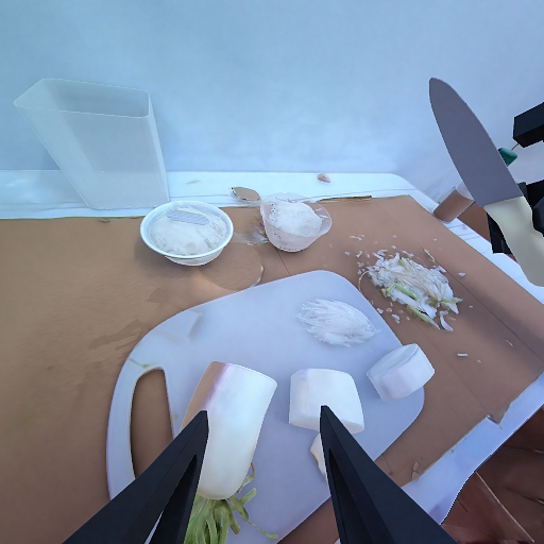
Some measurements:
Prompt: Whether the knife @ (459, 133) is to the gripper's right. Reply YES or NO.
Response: YES

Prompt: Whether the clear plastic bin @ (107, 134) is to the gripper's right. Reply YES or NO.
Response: NO

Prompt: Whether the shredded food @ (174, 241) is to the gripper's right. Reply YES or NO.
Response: NO

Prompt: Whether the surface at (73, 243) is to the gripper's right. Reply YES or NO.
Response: NO

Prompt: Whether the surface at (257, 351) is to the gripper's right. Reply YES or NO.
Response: NO

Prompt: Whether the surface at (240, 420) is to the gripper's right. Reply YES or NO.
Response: NO

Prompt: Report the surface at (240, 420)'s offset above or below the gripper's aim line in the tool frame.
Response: down 4.7 cm

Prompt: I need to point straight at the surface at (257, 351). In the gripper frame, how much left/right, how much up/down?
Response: left 1.2 cm / down 5.0 cm

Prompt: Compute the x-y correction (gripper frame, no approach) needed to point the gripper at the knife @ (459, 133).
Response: right 12.7 cm / up 14.8 cm

